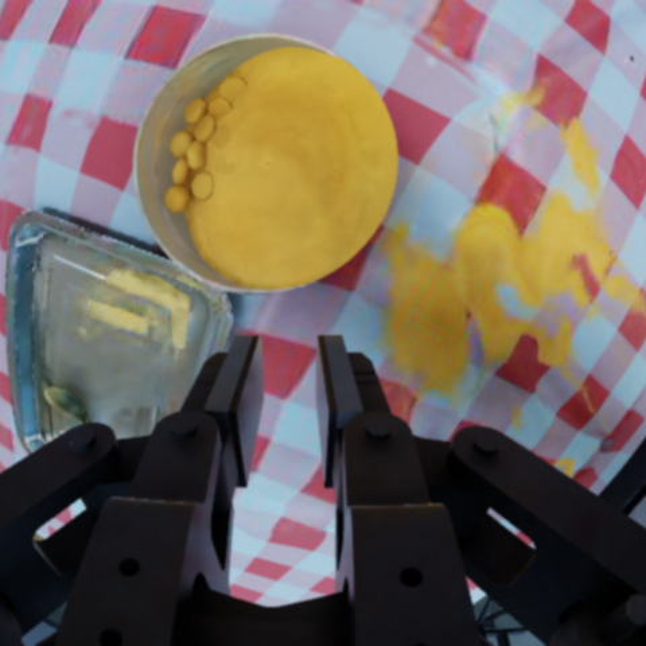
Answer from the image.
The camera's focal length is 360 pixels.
[request] Along the approach direction, how far must the gripper still advance to reach point (561, 131)?
A. 4.4 inches
B. 2.6 inches
[reply] A
[request] Along the approach direction, how far must the gripper still advance to reach the dark spoon located at (59, 400)?
A. 0.5 inches
B. 2.3 inches
C. 1.0 inches
D. 4.9 inches
[reply] D
[request] Along the approach direction, how far must the gripper still advance to reach point (2, 370)?
A. 2.7 inches
B. 5.5 inches
[reply] B
[request] Along the approach direction, how far must the gripper still advance to reach the beige bowl located at (150, 187)?
A. 5.6 inches
B. 3.3 inches
C. 16.1 inches
D. 9.5 inches
[reply] B
[request] Along the approach direction, how far must the gripper still advance to reach point (626, 330)?
A. 3.9 inches
B. 5.9 inches
[reply] A
[request] How far do I need to slide sideways to line up with the beige bowl located at (150, 187)?
A. right by 2.7 inches
B. left by 2.7 inches
[reply] B
[request] Left or right: where is the dark spoon located at (59, 400) relative to the jaws?
A. right
B. left
[reply] B
